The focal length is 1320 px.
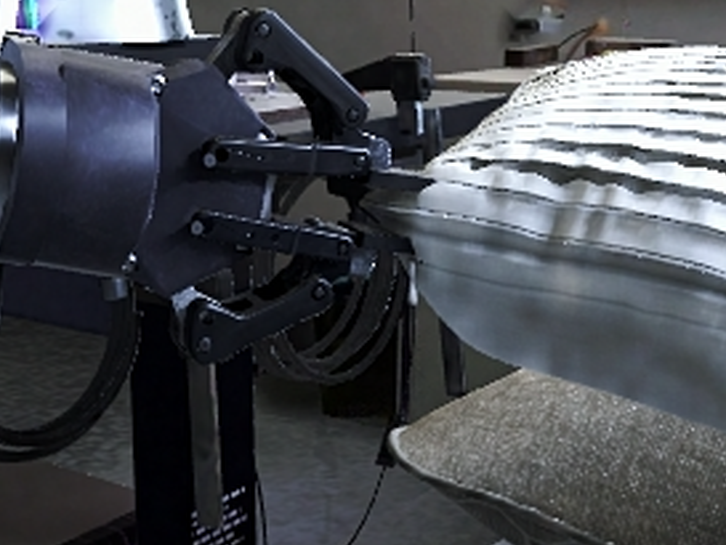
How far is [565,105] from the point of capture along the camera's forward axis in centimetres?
53.5

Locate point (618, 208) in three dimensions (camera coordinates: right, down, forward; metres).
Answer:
(0.094, -0.024, 0.488)

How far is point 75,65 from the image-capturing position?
1.430 ft

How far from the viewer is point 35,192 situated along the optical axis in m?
0.42

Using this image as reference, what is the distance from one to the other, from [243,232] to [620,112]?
0.16 m

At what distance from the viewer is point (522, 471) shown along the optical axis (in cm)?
78.2

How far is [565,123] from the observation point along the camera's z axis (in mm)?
520

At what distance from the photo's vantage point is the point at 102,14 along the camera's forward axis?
87.6 cm

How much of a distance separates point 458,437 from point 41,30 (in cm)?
38.2

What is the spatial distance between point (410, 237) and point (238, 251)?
68 millimetres

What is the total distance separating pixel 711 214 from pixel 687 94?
0.06 metres

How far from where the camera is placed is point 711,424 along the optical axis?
1.735ft

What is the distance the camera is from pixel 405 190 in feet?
1.66

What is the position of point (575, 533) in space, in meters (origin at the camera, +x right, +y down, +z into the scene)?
(0.120, 0.147, 0.753)

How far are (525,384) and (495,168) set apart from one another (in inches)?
13.38

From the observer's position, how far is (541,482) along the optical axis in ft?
2.54

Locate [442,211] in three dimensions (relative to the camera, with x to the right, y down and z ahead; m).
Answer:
(0.031, -0.023, 0.505)
